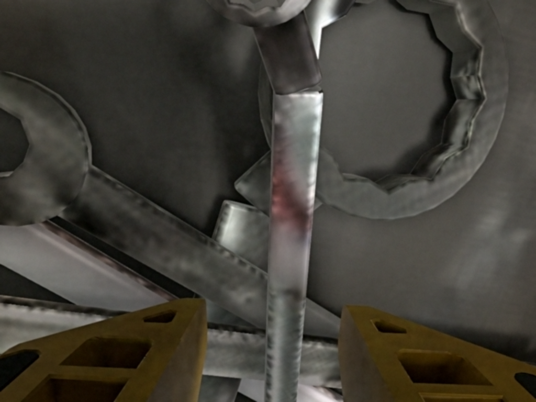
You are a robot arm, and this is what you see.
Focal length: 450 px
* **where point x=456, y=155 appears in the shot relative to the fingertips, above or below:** Above.
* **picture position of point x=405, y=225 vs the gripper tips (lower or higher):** Higher.
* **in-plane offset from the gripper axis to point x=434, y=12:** You'd move 2 inches to the right and 2 inches up.
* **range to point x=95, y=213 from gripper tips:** 2 inches.
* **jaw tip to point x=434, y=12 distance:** 3 inches.
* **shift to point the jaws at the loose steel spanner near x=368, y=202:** 1 inch to the right, 1 inch up.
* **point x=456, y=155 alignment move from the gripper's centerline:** 2 inches to the right, 1 inch up.
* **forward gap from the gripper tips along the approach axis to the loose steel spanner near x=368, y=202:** 1 inch.
